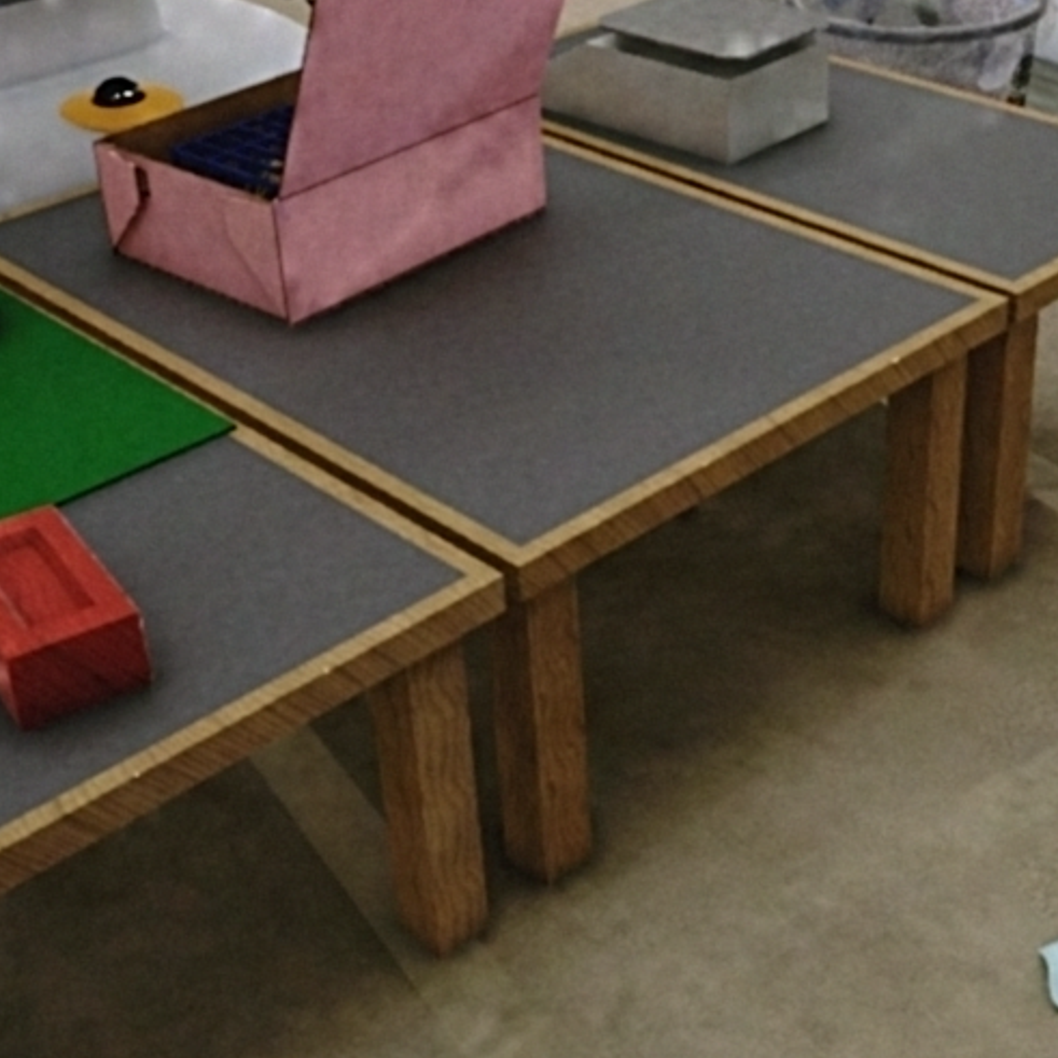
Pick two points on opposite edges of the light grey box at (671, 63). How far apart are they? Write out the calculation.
Real span ≈ 19.4 cm
Edges: (582, 43), (827, 100)
Apparent span = √((827 - 582)² + (100 - 43)²) = 252 px
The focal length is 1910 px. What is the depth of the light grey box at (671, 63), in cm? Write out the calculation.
Distance from the camera = focal length × real span / apparent span = 1910 × 19.4 / 252 = 147.0 cm
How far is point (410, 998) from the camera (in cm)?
103.3
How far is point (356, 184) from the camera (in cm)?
120.4
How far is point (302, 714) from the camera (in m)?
0.887
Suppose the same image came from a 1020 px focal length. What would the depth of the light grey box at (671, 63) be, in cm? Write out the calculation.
Distance from the camera = focal length × real span / apparent span = 1020 × 19.4 / 252 = 78.5 cm
